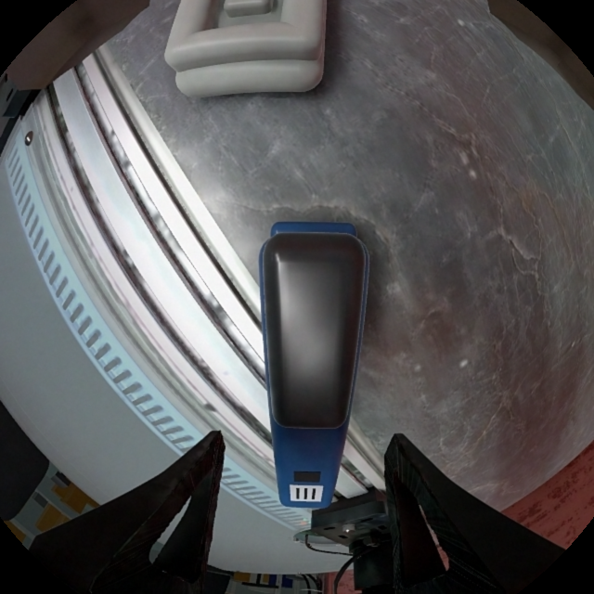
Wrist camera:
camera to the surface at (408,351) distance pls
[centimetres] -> 12.0 centimetres
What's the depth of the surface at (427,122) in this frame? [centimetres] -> 8.2 centimetres
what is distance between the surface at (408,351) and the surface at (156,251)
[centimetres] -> 13.5 centimetres
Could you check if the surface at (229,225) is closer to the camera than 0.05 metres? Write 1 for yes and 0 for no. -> 0
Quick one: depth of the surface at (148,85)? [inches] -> 3.1 inches
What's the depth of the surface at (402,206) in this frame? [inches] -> 3.8 inches
